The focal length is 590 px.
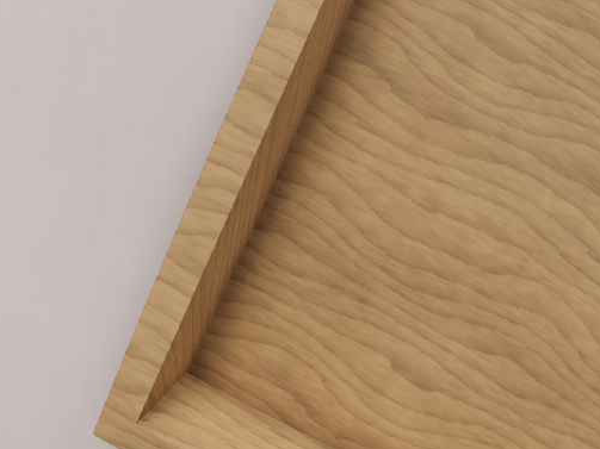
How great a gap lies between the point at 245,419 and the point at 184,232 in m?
0.06

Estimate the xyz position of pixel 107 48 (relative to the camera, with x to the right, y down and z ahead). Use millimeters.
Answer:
(-50, -48, 148)

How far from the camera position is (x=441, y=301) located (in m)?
0.14

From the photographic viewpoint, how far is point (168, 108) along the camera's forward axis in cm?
14.7

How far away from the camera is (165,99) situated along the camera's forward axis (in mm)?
147

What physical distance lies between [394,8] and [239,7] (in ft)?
0.13

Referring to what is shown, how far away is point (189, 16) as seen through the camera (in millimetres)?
145

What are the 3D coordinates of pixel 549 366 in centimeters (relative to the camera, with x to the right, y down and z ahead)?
(6.3, 3.3, 13.6)

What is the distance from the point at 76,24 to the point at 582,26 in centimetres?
13.1

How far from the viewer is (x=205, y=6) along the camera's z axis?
0.14 m

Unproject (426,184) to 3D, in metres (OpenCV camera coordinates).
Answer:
(0.030, -0.010, 0.137)

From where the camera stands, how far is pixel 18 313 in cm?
15.7

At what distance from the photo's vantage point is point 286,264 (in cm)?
14.2

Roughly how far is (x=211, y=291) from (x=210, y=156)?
3.4 cm

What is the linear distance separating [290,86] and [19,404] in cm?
12.7

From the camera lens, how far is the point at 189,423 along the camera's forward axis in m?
0.12

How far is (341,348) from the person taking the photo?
0.14m

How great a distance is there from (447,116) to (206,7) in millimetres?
66
